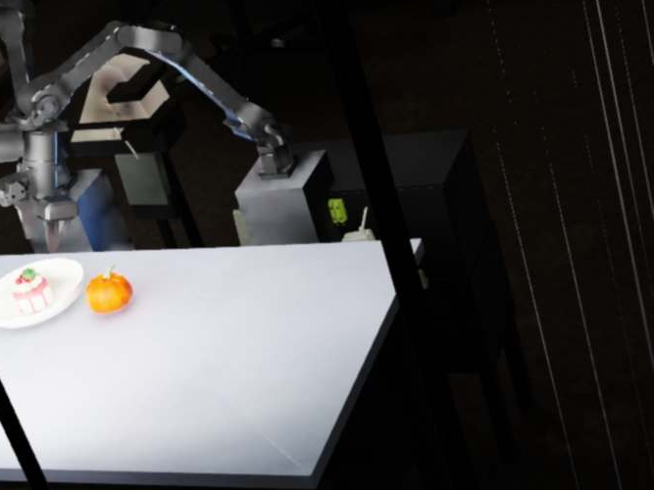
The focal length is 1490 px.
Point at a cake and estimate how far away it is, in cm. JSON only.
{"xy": [29, 286], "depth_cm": 260.7}
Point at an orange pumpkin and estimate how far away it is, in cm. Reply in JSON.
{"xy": [98, 292], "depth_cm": 251.5}
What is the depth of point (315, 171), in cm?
281.0
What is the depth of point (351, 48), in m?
1.50
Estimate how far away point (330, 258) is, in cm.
250.1
